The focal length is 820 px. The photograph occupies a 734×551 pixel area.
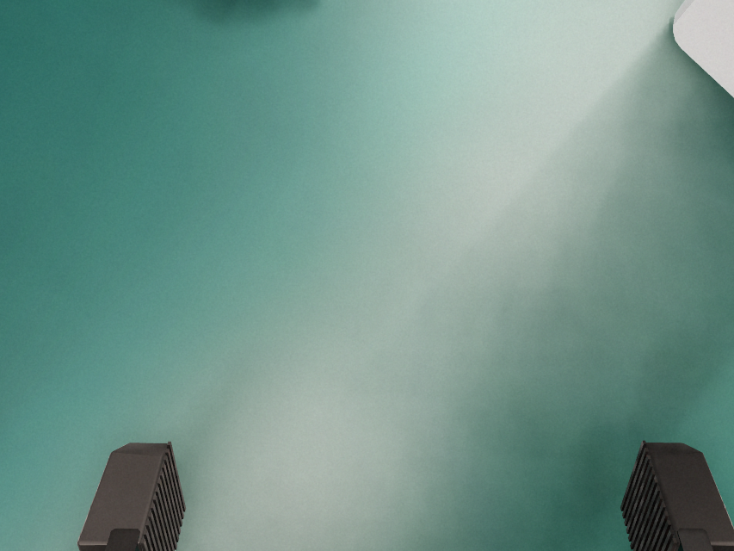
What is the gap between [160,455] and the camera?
0.400 ft

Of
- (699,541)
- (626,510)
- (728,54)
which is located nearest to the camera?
(699,541)

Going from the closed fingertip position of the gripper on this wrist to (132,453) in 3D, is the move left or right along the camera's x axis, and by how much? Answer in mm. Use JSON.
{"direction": "left", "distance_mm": 41}

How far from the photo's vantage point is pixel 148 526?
11.3 cm

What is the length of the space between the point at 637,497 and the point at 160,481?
7.2cm

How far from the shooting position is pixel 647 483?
0.119 meters

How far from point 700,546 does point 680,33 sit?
101 mm

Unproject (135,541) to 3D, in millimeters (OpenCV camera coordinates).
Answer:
(-31, 36, 110)

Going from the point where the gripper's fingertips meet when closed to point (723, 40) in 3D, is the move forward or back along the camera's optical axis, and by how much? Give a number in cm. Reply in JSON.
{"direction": "forward", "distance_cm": 2.0}

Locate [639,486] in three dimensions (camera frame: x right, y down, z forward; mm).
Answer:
(42, 32, 123)

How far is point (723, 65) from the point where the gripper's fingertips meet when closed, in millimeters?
98

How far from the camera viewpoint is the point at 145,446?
12.4 centimetres

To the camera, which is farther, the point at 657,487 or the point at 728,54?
the point at 728,54

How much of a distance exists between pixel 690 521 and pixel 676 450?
1.3cm

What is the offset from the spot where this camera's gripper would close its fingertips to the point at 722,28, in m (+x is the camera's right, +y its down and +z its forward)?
(0.059, -0.075, 0.018)

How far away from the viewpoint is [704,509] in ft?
0.366

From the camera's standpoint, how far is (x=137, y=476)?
11.9 centimetres

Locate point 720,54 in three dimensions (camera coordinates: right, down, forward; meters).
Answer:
(0.068, -0.042, 0.154)

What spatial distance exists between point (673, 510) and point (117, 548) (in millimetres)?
76

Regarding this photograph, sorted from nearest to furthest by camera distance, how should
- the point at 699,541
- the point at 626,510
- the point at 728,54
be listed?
the point at 699,541 → the point at 626,510 → the point at 728,54

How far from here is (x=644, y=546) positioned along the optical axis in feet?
0.396

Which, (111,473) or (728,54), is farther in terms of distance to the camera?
(728,54)

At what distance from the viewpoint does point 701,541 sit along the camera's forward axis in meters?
0.107

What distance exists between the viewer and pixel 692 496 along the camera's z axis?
4.46 inches

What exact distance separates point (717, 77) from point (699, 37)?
10 mm
